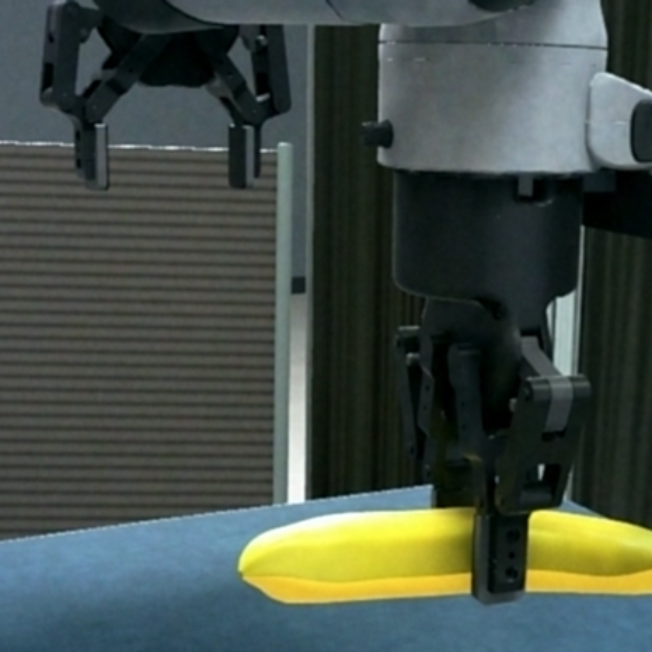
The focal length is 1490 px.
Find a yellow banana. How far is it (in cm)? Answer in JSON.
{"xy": [372, 544], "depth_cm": 57.7}
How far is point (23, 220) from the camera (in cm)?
173.8
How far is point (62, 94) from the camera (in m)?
0.83
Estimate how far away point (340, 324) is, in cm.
165.6
